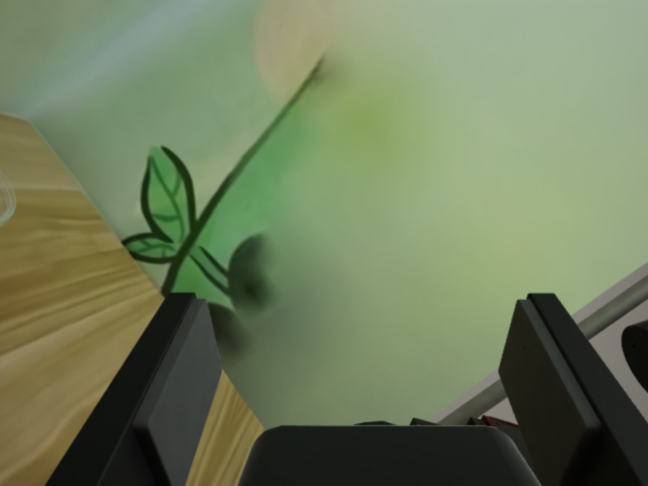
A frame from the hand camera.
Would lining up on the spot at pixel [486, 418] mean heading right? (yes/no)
Yes
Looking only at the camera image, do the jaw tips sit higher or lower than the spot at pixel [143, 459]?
Higher
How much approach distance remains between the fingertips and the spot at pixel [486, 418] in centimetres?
16
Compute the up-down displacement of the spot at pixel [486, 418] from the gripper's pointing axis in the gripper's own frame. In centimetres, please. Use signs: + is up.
-25
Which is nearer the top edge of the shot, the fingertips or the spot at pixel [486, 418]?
The fingertips
